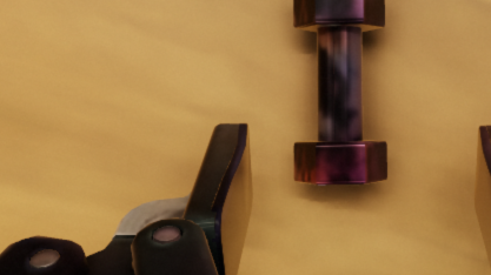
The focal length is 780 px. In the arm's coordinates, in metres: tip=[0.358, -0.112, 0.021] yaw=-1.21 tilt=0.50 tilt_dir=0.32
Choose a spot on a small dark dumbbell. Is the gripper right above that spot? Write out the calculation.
Small dark dumbbell: pixel (339, 101)
Where the gripper would land: (363, 154)
Gap right in the image ≈ -0.006 m
Gap up in the image ≈ 0.012 m
Image right, in the arm's axes = (cos(yaw), sin(yaw)) = (cos(-1.21), sin(-1.21)) = (0.353, -0.936)
Image up, in the arm's axes = (-sin(yaw), cos(yaw)) = (0.936, 0.353)
Move = gap right × image right + gap up × image up = -0.006 × (0.353, -0.936) + 0.012 × (0.936, 0.353) = (0.009, 0.010) m
Goal = tip + move = (0.358, -0.112) + (0.009, 0.010) = (0.367, -0.102) m
Distance to move = √(0.009² + 0.010²) = 0.013 m
Lined up (within 0.02 m)? 0.013 < 0.02, so yes
